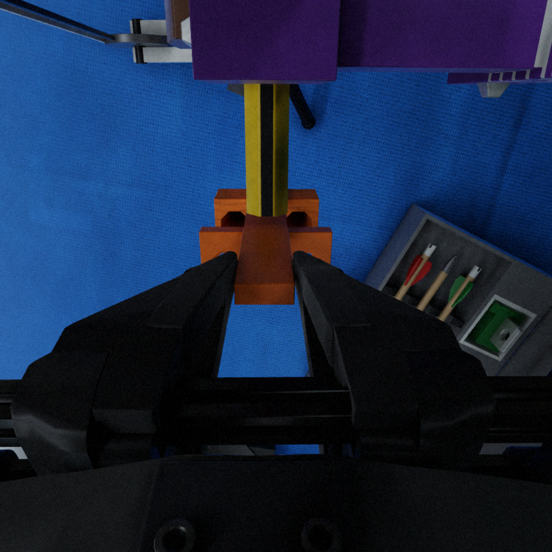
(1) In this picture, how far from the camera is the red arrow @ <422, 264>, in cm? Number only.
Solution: 43.3
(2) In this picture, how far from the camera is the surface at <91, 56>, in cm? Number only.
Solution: 39.5
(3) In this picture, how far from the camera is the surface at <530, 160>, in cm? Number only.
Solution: 43.6
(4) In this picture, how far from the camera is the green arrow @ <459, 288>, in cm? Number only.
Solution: 44.7
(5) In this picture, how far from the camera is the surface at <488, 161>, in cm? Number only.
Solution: 43.6
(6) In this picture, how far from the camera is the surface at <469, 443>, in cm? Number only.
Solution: 8.0
